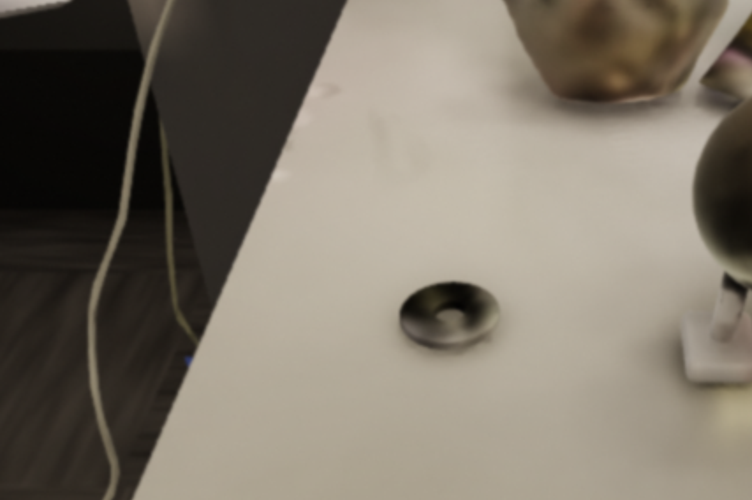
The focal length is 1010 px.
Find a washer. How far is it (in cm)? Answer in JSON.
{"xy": [423, 300], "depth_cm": 26.3}
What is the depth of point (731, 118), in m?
0.211
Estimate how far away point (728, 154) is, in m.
0.205
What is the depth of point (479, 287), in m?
0.266
